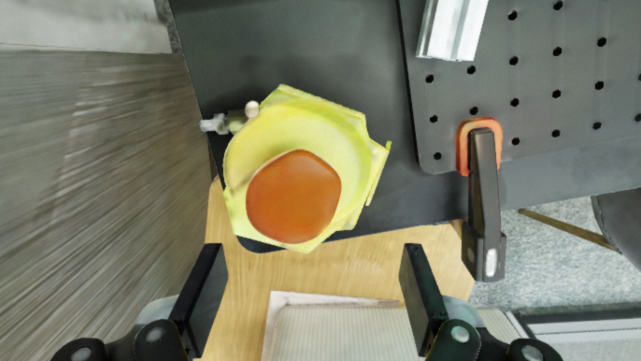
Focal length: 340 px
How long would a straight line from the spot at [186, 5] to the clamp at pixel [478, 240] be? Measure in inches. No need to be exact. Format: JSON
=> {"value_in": 9}
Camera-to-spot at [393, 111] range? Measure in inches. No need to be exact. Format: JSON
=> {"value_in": 9}
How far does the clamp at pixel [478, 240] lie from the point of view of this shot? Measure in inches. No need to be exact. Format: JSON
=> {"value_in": 8}
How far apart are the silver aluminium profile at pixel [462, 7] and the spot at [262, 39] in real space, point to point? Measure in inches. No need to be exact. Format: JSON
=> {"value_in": 5}
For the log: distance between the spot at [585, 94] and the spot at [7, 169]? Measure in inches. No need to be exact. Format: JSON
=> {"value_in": 18}
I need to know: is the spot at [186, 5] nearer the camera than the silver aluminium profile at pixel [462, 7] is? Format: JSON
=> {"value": false}
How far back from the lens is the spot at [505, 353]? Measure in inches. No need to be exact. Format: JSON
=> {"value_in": 4}
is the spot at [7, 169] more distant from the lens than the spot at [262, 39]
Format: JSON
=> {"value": true}
